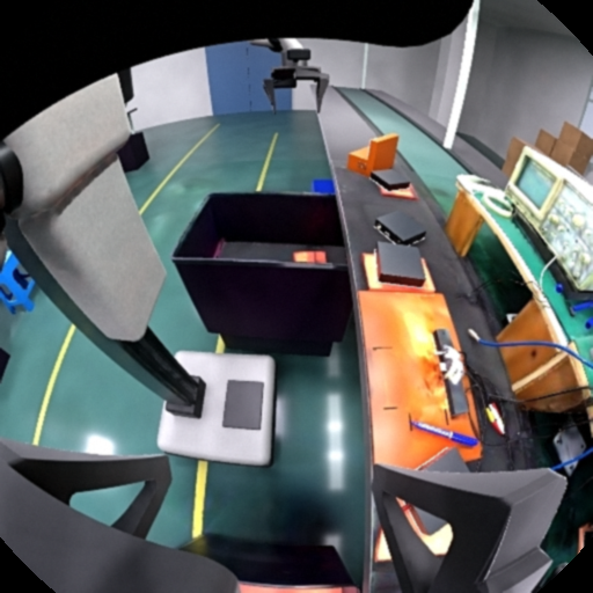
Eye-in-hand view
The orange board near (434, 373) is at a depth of 41.9 centimeters.
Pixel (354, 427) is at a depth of 107.1 centimeters.
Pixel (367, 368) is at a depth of 43.2 centimeters.
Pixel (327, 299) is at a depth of 87.0 centimeters.
